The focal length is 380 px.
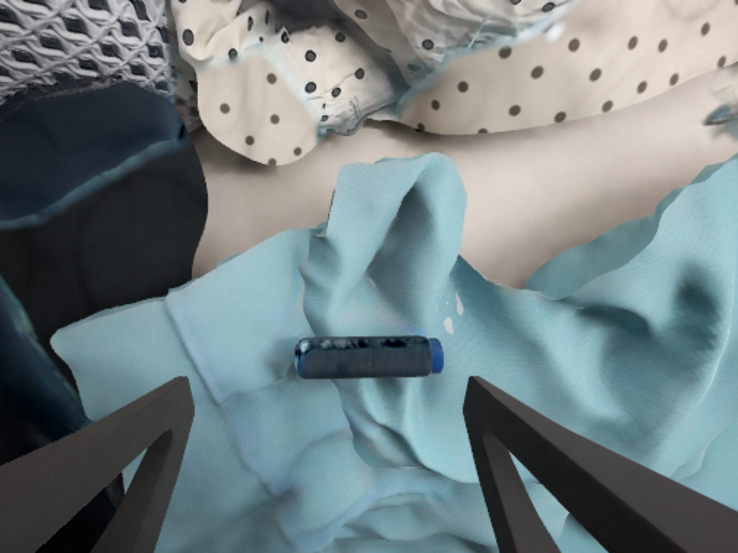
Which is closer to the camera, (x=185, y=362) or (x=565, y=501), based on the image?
(x=565, y=501)

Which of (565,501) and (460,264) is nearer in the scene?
(565,501)

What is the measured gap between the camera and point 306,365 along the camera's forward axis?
5.81 inches

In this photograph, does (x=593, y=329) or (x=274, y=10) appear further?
(x=274, y=10)

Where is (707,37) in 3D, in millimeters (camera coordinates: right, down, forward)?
(145, -103, 178)

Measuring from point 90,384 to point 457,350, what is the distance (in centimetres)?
16.2

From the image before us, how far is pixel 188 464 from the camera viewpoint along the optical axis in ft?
0.510

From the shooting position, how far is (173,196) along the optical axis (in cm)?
18.1

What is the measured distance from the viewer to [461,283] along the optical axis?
0.193 meters

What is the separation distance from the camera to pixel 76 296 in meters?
0.182

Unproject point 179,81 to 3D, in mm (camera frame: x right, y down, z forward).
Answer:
(-99, -101, 189)

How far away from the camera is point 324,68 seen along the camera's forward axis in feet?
0.622

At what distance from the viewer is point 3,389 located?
218 mm

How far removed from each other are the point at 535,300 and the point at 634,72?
4.20 inches

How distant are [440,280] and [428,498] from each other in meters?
0.117

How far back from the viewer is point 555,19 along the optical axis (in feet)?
0.503

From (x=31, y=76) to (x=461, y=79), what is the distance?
18.3 centimetres
